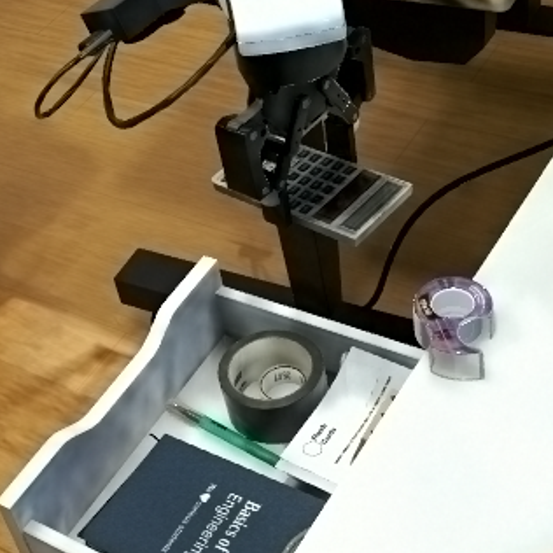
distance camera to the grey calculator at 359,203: 0.83m
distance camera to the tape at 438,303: 0.82m
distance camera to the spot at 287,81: 0.75m
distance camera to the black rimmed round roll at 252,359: 1.13m
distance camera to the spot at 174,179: 2.20m
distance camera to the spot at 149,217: 2.13m
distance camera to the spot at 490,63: 2.33m
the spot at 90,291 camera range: 2.01m
